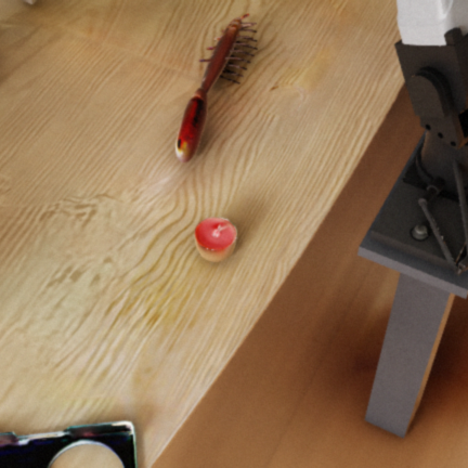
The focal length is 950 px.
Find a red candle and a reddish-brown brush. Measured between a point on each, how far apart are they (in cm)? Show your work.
Red candle: at (210, 245), depth ≈ 78.1 cm
Reddish-brown brush: at (194, 130), depth ≈ 85.7 cm
Offset in the image plane ≈ 10.4 cm
Depth offset = 85.7 − 78.1 = 7.6 cm
Straight-line distance = √(offset in the image plane² + depth offset²) = √(10.4² + 7.6²) = 12.9 cm
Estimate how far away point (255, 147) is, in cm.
88.0
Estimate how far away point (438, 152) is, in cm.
80.6
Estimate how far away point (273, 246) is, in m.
0.806
